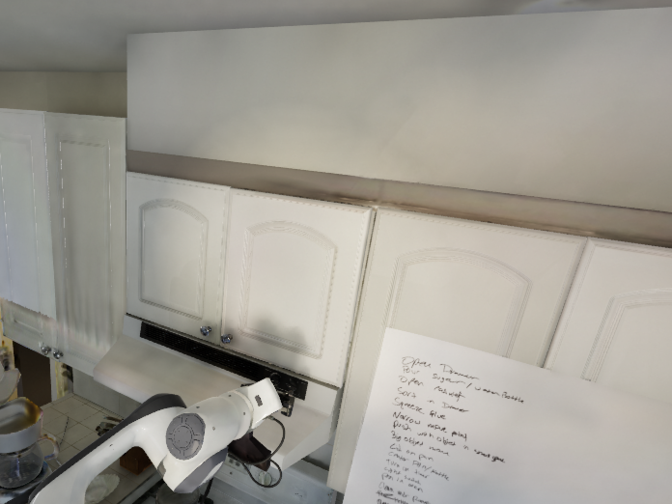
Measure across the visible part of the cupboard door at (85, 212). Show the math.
Physical span ≈ 89.4 cm
Endpoints: (85, 114), (86, 373)
Span in the image = √((86 − 85)² + (373 − 114)²) = 259 px
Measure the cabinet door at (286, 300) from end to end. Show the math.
Physical span ≈ 44.2 cm
Endpoints: (277, 365), (301, 198)
Span in the image = √((301 − 277)² + (365 − 198)²) = 169 px
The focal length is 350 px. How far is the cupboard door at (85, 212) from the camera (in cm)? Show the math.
Distance from the camera = focal length × physical span ÷ span in the image = 350 × 89.4 ÷ 259 = 120.8 cm
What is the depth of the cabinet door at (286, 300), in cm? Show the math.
Distance from the camera = focal length × physical span ÷ span in the image = 350 × 44.2 ÷ 169 = 91.5 cm
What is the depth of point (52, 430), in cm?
164.9
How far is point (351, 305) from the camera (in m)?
0.831
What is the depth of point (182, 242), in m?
1.009
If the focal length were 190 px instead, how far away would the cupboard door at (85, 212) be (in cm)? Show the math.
Distance from the camera = focal length × physical span ÷ span in the image = 190 × 89.4 ÷ 259 = 65.6 cm
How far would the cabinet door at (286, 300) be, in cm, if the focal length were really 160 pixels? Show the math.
Distance from the camera = focal length × physical span ÷ span in the image = 160 × 44.2 ÷ 169 = 41.8 cm
